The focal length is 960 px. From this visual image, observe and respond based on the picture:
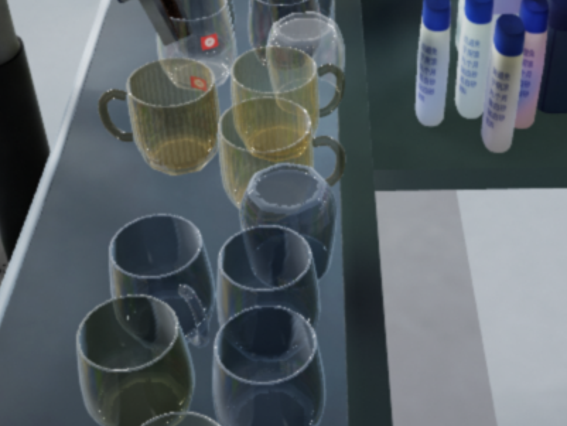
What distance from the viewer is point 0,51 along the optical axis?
1941 mm

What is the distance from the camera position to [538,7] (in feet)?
3.220

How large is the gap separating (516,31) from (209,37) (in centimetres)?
31.7

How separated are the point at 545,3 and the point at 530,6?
1.7cm

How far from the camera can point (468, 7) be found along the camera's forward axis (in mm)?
1006

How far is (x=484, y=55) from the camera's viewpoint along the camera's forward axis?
1031 mm

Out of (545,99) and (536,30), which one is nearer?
(536,30)

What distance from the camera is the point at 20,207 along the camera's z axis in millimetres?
2180

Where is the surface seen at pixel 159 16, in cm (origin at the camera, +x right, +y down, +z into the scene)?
(-12.8, -20.2, 98.9)

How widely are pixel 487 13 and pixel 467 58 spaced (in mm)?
59

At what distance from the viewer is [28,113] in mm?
2058

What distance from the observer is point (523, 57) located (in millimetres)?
1010

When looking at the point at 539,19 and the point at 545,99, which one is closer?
the point at 539,19

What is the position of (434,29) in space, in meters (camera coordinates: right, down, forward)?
(0.159, -0.193, 0.997)

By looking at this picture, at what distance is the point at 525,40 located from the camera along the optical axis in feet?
3.277

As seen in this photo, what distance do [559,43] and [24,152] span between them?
137.0 centimetres
